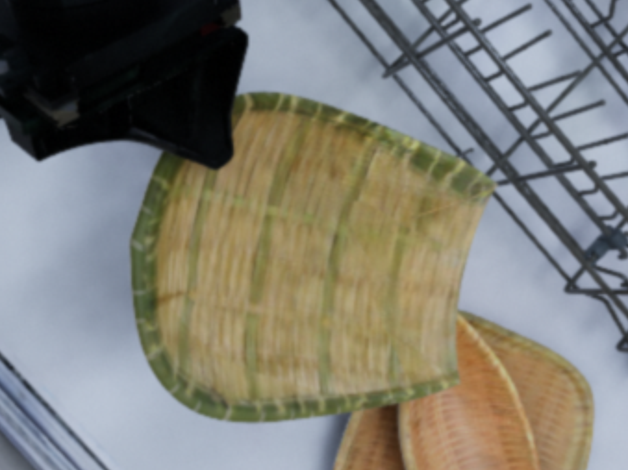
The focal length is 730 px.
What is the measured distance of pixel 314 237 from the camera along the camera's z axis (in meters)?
0.417

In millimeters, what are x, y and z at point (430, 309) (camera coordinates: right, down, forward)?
(70, 46, 452)

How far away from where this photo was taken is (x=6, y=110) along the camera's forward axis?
248 millimetres

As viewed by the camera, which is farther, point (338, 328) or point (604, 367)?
point (604, 367)

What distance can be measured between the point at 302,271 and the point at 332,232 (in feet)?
0.093

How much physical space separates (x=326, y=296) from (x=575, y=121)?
332 mm

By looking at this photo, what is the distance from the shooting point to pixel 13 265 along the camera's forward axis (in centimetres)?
48.2

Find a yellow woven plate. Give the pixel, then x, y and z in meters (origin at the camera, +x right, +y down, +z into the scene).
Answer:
[336, 243], at (0.012, 0.005, 0.425)

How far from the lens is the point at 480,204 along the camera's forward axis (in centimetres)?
44.8

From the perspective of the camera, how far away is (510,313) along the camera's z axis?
618 millimetres

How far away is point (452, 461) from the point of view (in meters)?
0.573

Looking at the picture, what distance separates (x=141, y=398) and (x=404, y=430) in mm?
189

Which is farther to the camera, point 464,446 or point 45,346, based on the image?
point 464,446

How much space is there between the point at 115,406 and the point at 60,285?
3.73 inches

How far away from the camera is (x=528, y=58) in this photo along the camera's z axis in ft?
2.081

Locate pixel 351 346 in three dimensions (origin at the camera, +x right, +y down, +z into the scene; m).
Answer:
(0.021, 0.066, 0.428)

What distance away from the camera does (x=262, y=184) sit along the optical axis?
391 millimetres

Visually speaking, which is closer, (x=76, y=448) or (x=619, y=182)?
(x=76, y=448)
